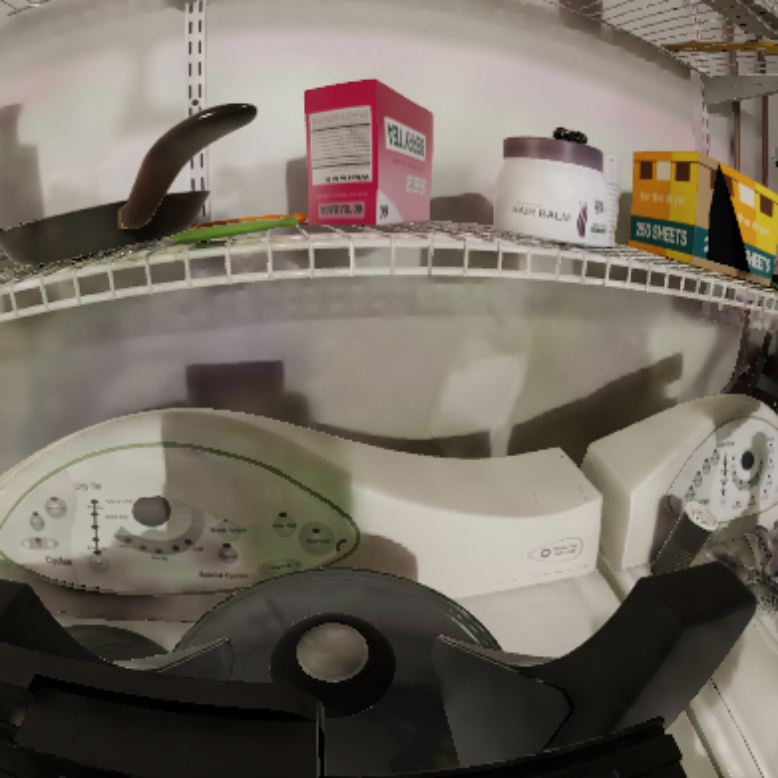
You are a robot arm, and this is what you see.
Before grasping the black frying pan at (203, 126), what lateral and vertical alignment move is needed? left: 5.2 cm / up: 18.6 cm
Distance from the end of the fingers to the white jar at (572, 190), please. about 34.6 cm
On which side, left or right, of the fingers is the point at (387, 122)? right
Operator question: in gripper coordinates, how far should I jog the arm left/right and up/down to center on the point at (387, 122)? right: 4.5 cm / up: 24.2 cm
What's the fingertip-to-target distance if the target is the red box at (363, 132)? about 34.8 cm
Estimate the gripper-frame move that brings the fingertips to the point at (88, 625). left: 22.6 cm / down: 17.3 cm / forward: 14.2 cm
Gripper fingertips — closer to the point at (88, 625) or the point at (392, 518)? the point at (392, 518)
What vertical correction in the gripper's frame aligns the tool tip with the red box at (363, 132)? up: 22.9 cm
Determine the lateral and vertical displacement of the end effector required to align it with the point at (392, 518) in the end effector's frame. right: 5.4 cm / down: 8.6 cm
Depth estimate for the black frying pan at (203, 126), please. about 14.4 cm
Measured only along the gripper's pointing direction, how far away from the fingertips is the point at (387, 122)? about 27.0 cm
